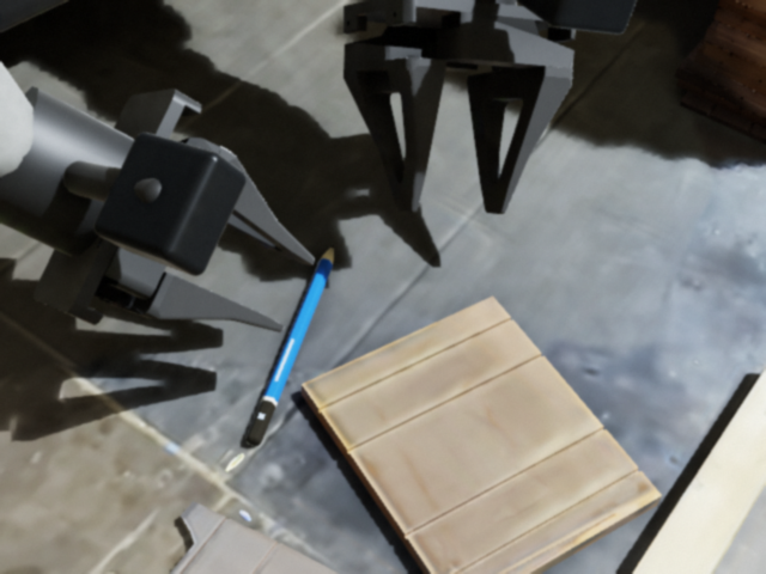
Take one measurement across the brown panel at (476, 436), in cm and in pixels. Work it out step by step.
True size ~ 13.8 cm
Opposite edges: (407, 335), (561, 561)
Size in pixels = sqrt((561 - 407)**2 + (561 - 335)**2) = 273 px
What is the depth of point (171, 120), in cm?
47.2
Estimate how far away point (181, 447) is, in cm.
54.6
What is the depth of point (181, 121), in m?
0.689
